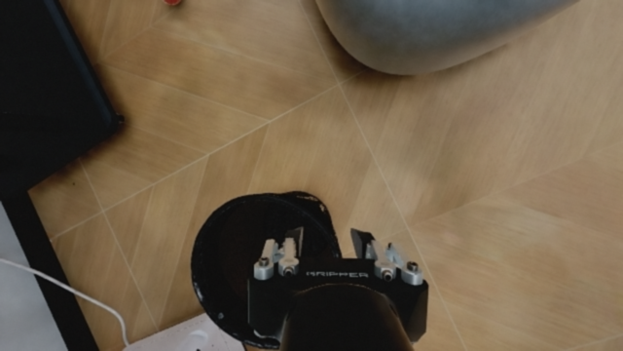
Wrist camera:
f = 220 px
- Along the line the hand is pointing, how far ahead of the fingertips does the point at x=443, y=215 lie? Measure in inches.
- 11.8in
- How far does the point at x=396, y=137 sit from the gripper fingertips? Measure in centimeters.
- 38.9cm
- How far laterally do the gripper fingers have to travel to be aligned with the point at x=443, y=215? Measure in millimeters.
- 298mm to the right
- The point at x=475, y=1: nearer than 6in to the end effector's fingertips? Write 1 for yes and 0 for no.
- 0
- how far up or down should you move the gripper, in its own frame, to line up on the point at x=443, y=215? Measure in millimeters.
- 61mm down
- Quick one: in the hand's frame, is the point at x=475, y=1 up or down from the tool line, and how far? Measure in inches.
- 11.0in up
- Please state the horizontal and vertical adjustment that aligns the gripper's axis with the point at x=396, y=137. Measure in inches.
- 7.3in to the right, 5.1in up
